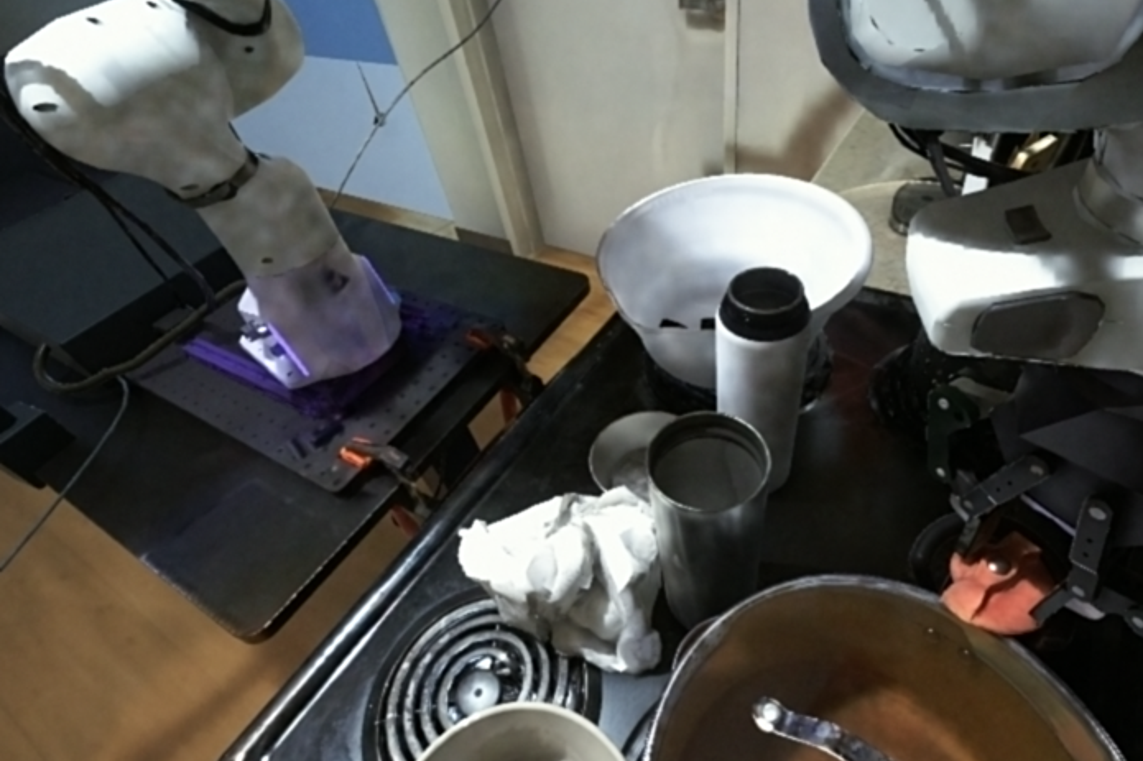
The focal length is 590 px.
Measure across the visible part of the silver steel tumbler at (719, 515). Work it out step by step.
Actual size: about 7.4 cm
Edge pixels: (654, 527), (766, 508)
Size in the image = sqrt((766 - 654)^2 + (527 - 508)^2) = 114 px
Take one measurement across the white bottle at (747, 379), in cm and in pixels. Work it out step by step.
Actual size: about 6.8 cm
Edge pixels: (717, 379), (804, 379)
Size in the image = 804 - 717 = 87 px
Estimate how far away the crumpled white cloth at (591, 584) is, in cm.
45.6
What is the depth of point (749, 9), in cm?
141.0
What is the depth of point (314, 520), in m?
0.640
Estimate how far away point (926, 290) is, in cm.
19.0
